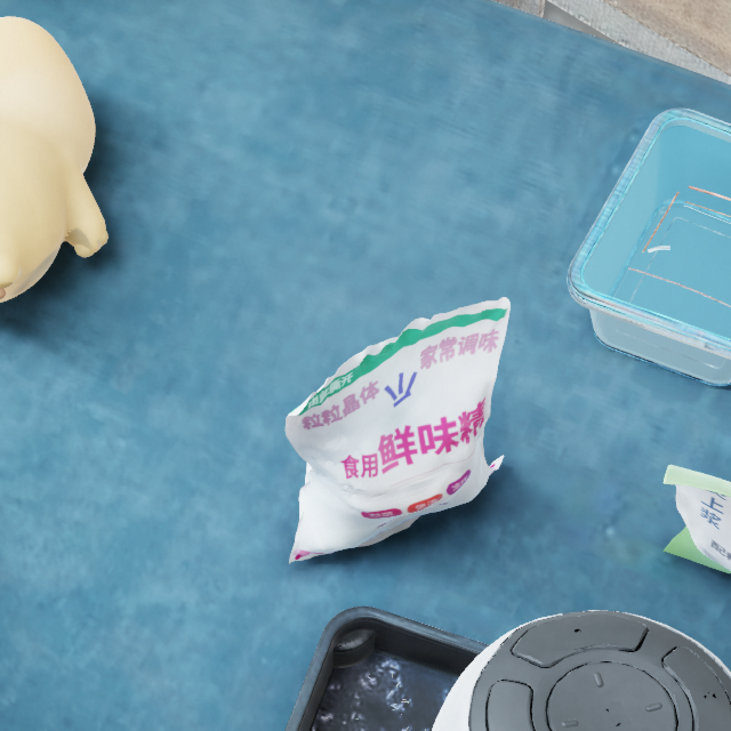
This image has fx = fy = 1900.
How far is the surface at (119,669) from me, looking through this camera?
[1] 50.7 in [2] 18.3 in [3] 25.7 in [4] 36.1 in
4
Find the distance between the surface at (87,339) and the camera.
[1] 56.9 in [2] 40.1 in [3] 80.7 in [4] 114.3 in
2
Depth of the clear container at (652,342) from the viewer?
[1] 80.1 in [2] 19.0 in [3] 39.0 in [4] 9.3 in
3
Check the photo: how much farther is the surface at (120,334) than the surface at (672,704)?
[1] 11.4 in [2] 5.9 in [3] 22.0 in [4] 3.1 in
3
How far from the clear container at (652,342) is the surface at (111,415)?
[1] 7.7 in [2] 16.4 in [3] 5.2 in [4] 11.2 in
4
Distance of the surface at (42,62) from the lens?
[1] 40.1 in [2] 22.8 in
1
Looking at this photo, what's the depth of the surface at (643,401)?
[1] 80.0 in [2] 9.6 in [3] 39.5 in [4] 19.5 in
3
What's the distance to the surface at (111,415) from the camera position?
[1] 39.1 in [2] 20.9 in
1
